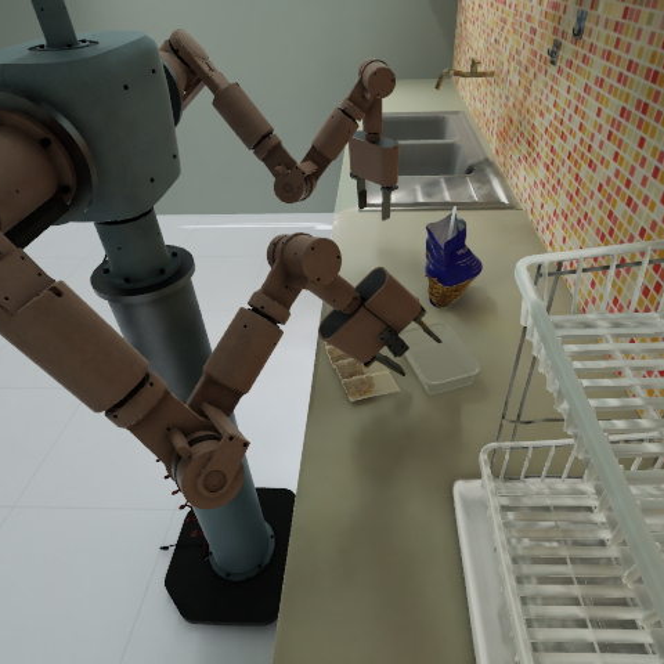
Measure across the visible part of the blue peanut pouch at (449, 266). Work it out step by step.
Physical span ≈ 17.4 cm
Endpoints: (432, 222), (460, 294)
Apparent span = √((460 - 432)² + (294 - 222)²) = 77 px
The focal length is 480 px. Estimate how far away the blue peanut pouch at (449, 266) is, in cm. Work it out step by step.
Distance = focal length · physical span / apparent span = 480 · 17.4 / 77 = 108.5 cm
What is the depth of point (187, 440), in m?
0.526
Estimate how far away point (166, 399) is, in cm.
52.6
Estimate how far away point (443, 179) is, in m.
1.727
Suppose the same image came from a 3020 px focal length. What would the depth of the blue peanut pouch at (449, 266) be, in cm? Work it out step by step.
Distance = focal length · physical span / apparent span = 3020 · 17.4 / 77 = 682.4 cm
